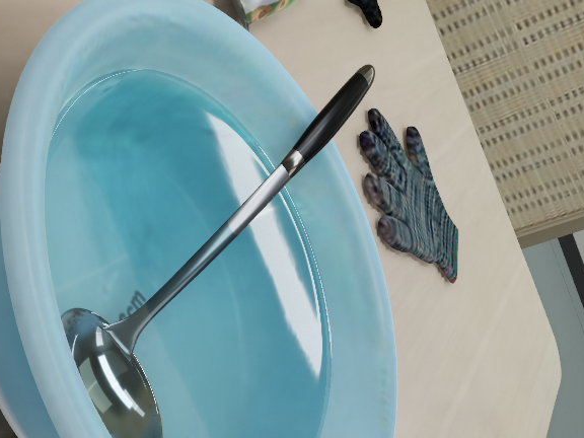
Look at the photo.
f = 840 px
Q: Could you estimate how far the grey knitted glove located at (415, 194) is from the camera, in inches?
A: 29.7 inches, roughly.
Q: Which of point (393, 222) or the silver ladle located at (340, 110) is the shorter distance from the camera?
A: It looks like the silver ladle located at (340, 110) is nearer.
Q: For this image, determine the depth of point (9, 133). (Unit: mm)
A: 273 millimeters from the camera.
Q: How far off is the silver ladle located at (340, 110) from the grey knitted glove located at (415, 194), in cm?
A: About 31.0 centimeters apart.
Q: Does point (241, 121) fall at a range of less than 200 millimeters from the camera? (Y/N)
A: N
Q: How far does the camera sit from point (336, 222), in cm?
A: About 47.0 centimeters from the camera.
